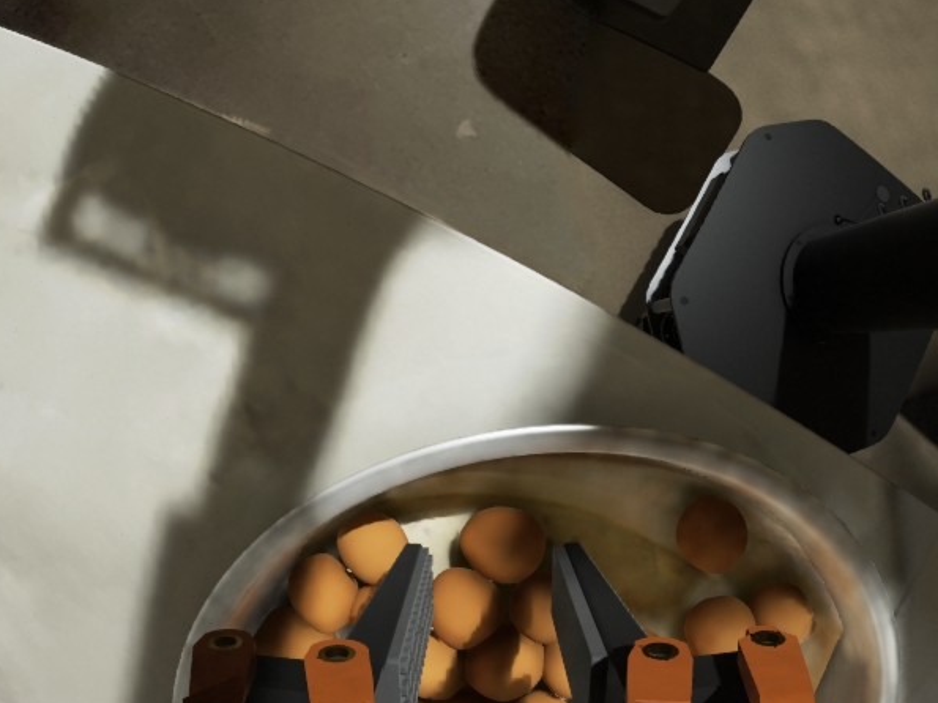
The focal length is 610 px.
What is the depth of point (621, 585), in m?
0.22
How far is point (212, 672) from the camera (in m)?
0.08
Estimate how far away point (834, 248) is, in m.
0.73
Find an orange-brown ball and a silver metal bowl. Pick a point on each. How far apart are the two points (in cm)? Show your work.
Orange-brown ball: pixel (492, 552), depth ~ 19.2 cm
Silver metal bowl: pixel (864, 691), depth ~ 18.0 cm
Offset across the image ~ 15.8 cm
Depth offset = 19.2 - 18.0 = 1.2 cm
Total distance = sqrt(offset across the image**2 + depth offset**2) = sqrt(15.8**2 + 1.2**2) = 15.8 cm
